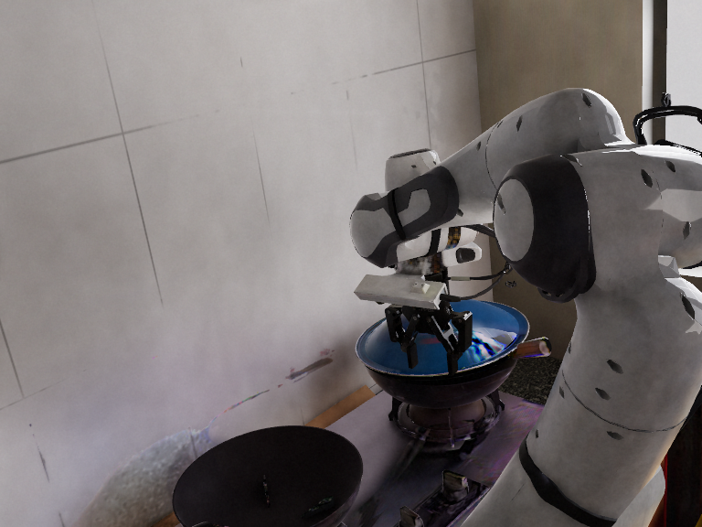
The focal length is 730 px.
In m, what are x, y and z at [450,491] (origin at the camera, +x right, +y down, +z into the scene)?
(0.162, 0.373, 1.200)

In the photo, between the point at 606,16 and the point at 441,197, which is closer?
the point at 441,197

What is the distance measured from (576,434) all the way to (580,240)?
177mm

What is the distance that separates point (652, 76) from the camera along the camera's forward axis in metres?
1.545

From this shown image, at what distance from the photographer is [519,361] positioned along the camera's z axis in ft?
5.889

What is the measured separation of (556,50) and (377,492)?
1.014 meters

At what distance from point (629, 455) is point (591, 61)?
115.8 cm

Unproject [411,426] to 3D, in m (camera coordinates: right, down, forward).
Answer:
(0.116, 0.311, 1.402)

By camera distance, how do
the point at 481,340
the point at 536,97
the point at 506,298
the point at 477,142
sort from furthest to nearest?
the point at 506,298 > the point at 536,97 > the point at 481,340 > the point at 477,142

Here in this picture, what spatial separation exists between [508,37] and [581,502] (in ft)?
4.155

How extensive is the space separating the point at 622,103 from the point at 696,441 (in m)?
0.796

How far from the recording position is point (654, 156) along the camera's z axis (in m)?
0.597

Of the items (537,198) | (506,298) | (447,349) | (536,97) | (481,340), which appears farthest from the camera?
(506,298)

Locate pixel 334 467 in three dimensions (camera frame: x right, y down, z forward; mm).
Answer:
(-28, 332, 1198)

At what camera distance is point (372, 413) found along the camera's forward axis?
149.2 centimetres

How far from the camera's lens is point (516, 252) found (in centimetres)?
59.2

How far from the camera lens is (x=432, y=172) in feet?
2.629

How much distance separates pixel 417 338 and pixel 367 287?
0.288 meters

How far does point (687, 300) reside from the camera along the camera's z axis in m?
0.566

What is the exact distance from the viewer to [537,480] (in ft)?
2.184

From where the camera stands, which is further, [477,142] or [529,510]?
[477,142]

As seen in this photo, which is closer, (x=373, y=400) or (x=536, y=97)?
(x=373, y=400)

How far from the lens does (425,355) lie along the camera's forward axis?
129.2 centimetres
